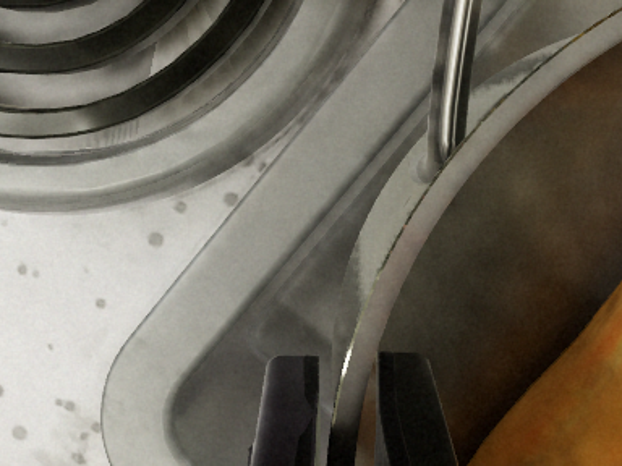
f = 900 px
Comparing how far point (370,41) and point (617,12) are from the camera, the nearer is point (617,12).
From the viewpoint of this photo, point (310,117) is 181 mm away.
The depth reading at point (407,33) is 177 mm.
